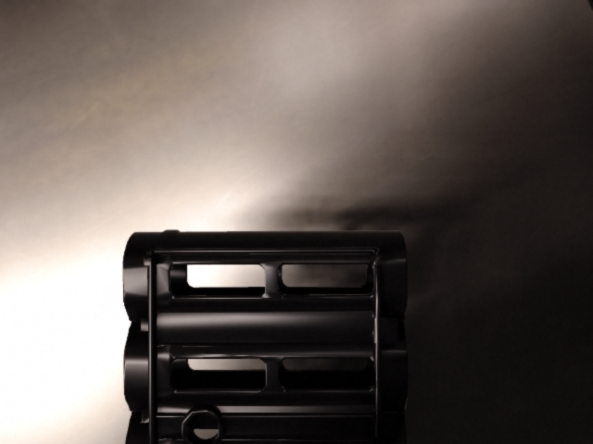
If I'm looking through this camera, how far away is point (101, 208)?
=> 0.198 m
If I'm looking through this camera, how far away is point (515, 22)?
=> 0.197 m
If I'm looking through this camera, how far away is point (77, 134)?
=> 0.198 m
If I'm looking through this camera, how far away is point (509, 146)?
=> 0.197 m
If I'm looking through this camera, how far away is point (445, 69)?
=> 0.197 m
